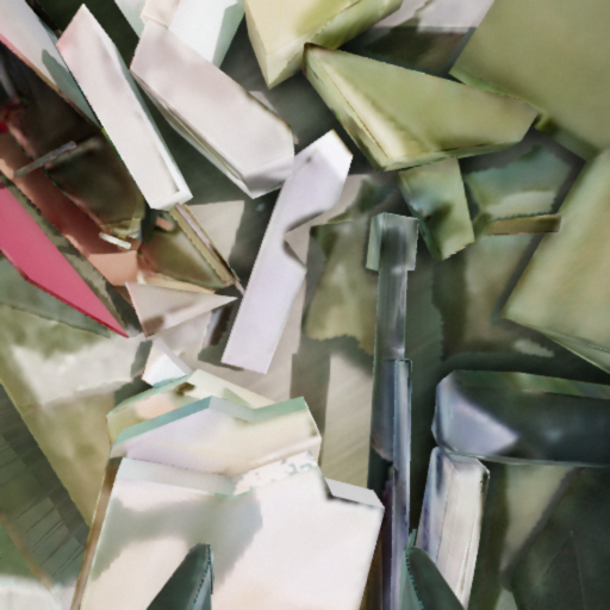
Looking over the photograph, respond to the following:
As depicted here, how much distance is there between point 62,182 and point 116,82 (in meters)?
0.055

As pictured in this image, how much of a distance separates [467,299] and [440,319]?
14 millimetres

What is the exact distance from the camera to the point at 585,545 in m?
0.178

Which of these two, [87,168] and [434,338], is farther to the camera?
[434,338]

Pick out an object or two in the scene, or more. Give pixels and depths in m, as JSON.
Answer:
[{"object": "loose offcut", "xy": [217, 101], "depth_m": 0.131}, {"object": "pale wooden strip", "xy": [315, 180], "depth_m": 0.170}, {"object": "olive-green wooden wedge", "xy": [423, 105], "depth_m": 0.167}, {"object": "wood chip", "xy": [444, 232], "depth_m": 0.178}]

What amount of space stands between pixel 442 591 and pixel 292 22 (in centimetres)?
16.2

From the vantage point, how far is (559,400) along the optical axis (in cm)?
17.4

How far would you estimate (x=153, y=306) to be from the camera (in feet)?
0.579

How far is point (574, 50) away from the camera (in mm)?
137

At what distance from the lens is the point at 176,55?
12.9cm

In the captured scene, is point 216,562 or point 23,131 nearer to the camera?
point 216,562

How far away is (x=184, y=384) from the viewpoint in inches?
6.71

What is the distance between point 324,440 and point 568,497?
10.7 centimetres

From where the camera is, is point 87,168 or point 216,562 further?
point 87,168

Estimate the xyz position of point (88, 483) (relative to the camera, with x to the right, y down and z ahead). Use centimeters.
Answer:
(-9.1, 7.5, 19.5)

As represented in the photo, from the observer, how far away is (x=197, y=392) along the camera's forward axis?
170mm

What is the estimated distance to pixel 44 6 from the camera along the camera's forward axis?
17.8 centimetres

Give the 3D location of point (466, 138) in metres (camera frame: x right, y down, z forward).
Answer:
(0.059, -0.061, 0.169)
